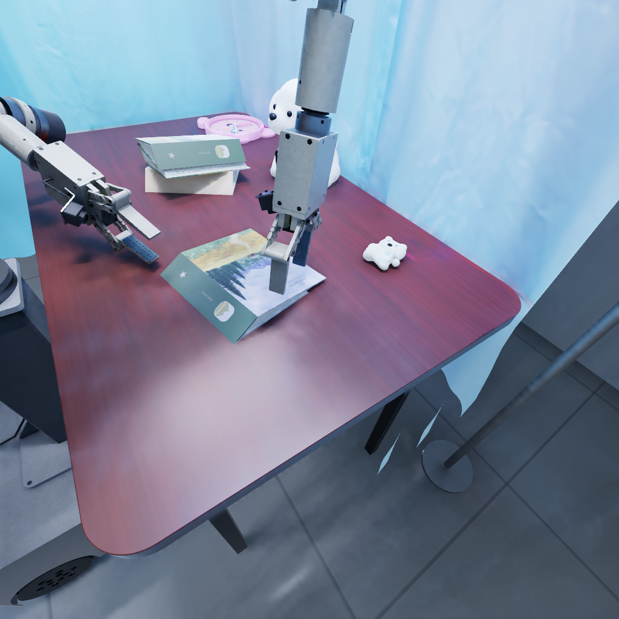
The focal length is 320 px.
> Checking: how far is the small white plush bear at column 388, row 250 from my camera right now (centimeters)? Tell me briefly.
54.3 cm or so.
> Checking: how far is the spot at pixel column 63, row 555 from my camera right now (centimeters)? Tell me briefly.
68.4 cm or so.
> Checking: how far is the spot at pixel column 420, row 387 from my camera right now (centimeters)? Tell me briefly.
123.6 cm or so.
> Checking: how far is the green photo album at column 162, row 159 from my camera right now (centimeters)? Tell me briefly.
61.9 cm or so.
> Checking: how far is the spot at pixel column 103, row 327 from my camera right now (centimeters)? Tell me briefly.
42.8 cm or so.
